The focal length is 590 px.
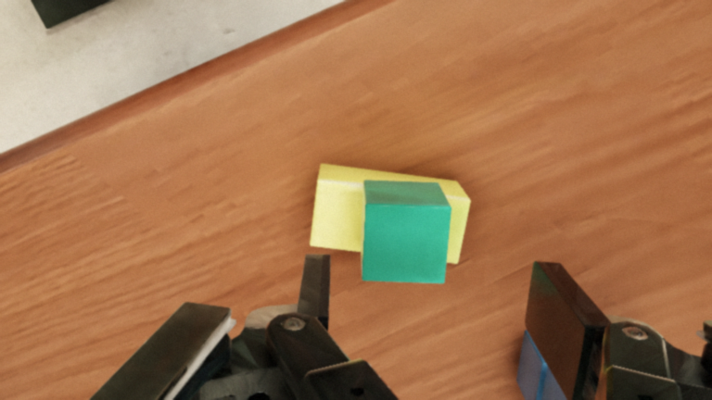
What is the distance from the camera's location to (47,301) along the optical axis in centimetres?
27.1

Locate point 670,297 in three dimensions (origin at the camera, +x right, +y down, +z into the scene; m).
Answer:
(0.148, 0.046, 0.275)

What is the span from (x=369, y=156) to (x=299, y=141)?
3.1 centimetres

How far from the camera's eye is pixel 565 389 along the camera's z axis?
0.141 meters

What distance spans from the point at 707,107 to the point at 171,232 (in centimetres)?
23.7

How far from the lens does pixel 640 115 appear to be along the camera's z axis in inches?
9.76

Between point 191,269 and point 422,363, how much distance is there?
0.389ft

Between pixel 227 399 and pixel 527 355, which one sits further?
pixel 527 355

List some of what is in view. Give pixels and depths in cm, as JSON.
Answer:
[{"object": "green cube", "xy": [407, 239], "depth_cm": 19.9}]

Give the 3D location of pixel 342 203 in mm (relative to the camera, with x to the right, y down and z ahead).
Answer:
(-5, 1, 227)

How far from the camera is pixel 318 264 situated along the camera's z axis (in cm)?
15.6

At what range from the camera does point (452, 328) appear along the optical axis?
27.8cm

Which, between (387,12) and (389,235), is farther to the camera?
(387,12)

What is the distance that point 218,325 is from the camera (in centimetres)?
11.2

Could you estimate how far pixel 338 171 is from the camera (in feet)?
0.791

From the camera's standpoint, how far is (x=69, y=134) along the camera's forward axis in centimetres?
25.0

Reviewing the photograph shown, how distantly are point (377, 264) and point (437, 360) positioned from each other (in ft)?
0.340

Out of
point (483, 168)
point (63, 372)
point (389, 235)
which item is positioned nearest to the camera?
point (389, 235)
